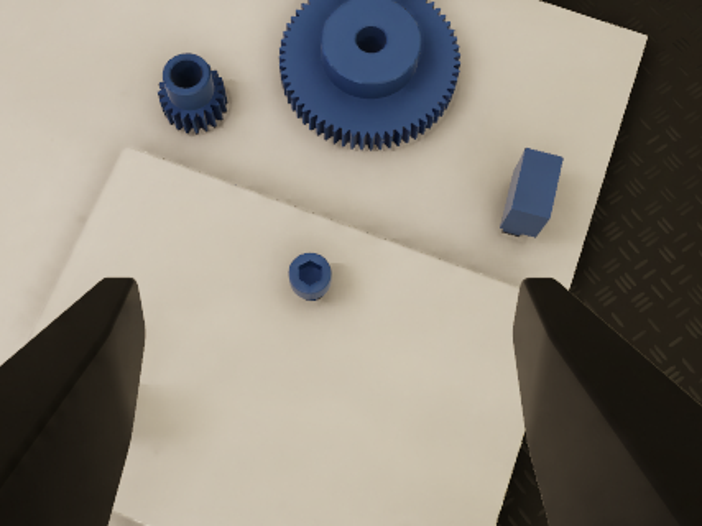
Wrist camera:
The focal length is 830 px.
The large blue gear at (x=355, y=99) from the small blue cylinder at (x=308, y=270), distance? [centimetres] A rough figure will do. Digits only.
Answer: 7
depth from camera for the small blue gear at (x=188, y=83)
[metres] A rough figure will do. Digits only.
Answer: 0.28
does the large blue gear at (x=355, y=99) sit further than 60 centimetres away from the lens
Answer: No.
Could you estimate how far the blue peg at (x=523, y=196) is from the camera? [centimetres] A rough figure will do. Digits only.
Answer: 25
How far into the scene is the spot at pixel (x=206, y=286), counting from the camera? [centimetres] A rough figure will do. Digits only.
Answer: 26
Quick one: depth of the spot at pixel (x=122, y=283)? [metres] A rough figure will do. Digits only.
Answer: 0.10
